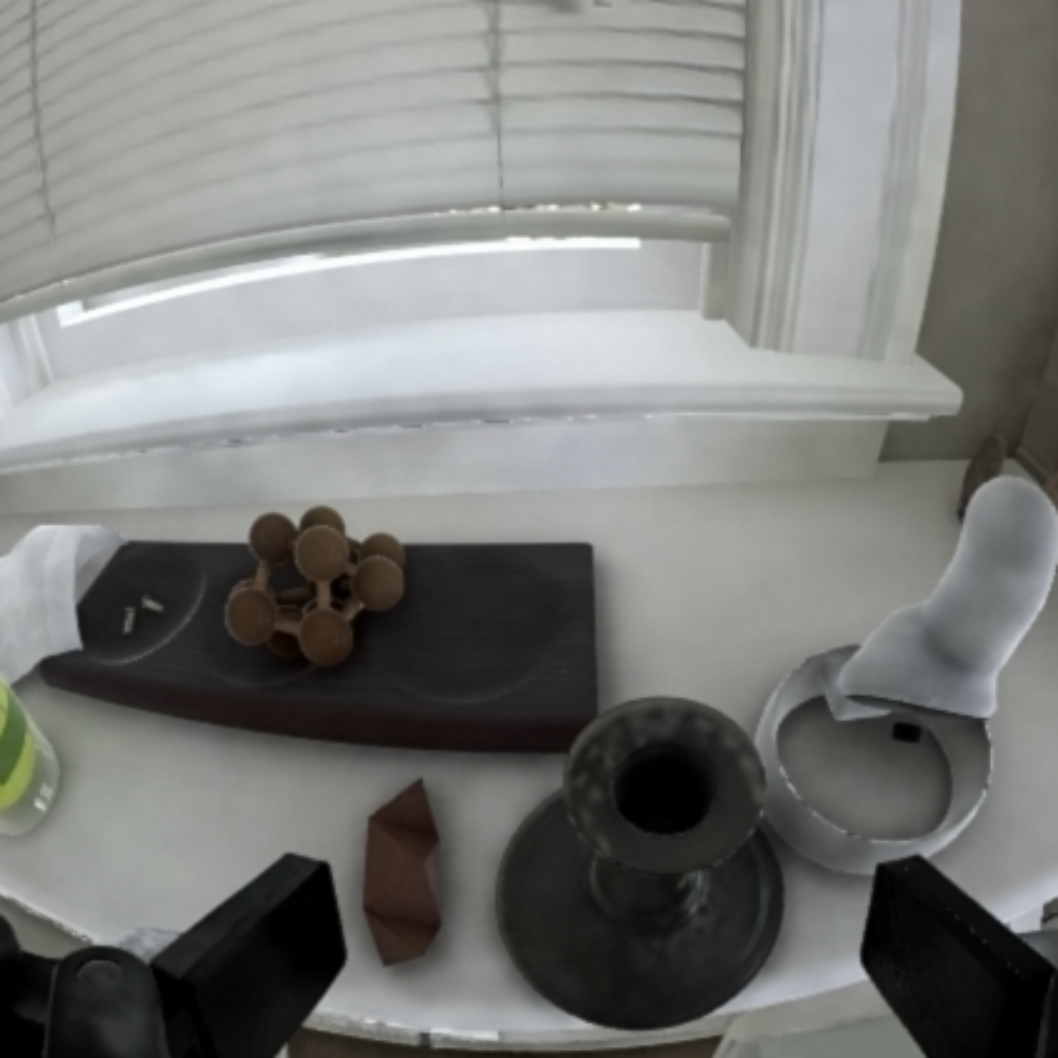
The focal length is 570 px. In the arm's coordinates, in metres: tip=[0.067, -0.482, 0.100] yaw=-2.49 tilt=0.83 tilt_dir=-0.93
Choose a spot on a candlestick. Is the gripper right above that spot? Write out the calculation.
Candlestick: pixel (634, 831)
Going straight down, the gripper lands at: (601, 964)
Gap right in the picture ≈ 0.006 m
Gap up in the picture ≈ 0.017 m
Picture right, in the arm's axes = (cos(yaw), sin(yaw)) = (cos(-2.49), sin(-2.49)) = (-0.795, -0.606)
Picture up, in the arm's axes = (-sin(yaw), cos(yaw)) = (0.606, -0.795)
Move = gap right × picture right + gap up × picture up = 0.006 × (-0.795, -0.606) + 0.017 × (0.606, -0.795) = (0.006, -0.017) m
Target = tip + move = (0.067, -0.482) + (0.006, -0.017) = (0.073, -0.499) m
Distance to move = √(0.006² + (-0.017)²) = 0.018 m
Lined up (within 0.02 m)? 0.018 < 0.02, so yes
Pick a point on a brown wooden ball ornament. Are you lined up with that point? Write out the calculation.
Brown wooden ball ornament: pixel (318, 629)
Going straight down, the gripper lands at: (601, 964)
Gap right in the picture ≈ -0.113 m
Gap up in the picture ≈ 0.109 m
Picture right, in the arm's axes = (cos(yaw), sin(yaw)) = (cos(-2.49), sin(-2.49)) = (-0.795, -0.606)
Picture up, in the arm's axes = (-sin(yaw), cos(yaw)) = (0.606, -0.795)
Move = gap right × picture right + gap up × picture up = -0.113 × (-0.795, -0.606) + 0.109 × (0.606, -0.795) = (0.156, -0.018) m
Target = tip + move = (0.067, -0.482) + (0.156, -0.018) = (0.223, -0.500) m
Distance to move = √(0.156² + (-0.018)²) = 0.157 m
Lined up (within 0.02 m)? 0.157 ≥ 0.02, so no
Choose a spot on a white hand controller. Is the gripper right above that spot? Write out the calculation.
White hand controller: pixel (936, 646)
Going straight down, the gripper lands at: (601, 964)
Gap right in the picture ≈ 0.107 m
Gap up in the picture ≈ 0.077 m
Picture right, in the arm's axes = (cos(yaw), sin(yaw)) = (cos(-2.49), sin(-2.49)) = (-0.795, -0.606)
Picture up, in the arm's axes = (-sin(yaw), cos(yaw)) = (0.606, -0.795)
Move = gap right × picture right + gap up × picture up = 0.107 × (-0.795, -0.606) + 0.077 × (0.606, -0.795) = (-0.038, -0.126) m
Target = tip + move = (0.067, -0.482) + (-0.038, -0.126) = (0.029, -0.608) m
Distance to move = √((-0.038)² + (-0.126)²) = 0.132 m
Lined up (within 0.02 m)? 0.132 ≥ 0.02, so no
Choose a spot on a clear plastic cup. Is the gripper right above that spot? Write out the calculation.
Clear plastic cup: pixel (6, 739)
Going straight down, the gripper lands at: (601, 964)
Gap right in the picture ≈ -0.243 m
Gap up in the picture ≈ 0.017 m
Picture right, in the arm's axes = (cos(yaw), sin(yaw)) = (cos(-2.49), sin(-2.49)) = (-0.795, -0.606)
Picture up, in the arm's axes = (-sin(yaw), cos(yaw)) = (0.606, -0.795)
Move = gap right × picture right + gap up × picture up = -0.243 × (-0.795, -0.606) + 0.017 × (0.606, -0.795) = (0.203, 0.134) m
Target = tip + move = (0.067, -0.482) + (0.203, 0.134) = (0.270, -0.348) m
Distance to move = √(0.203² + 0.134²) = 0.243 m
Lined up (within 0.02 m)? 0.243 ≥ 0.02, so no
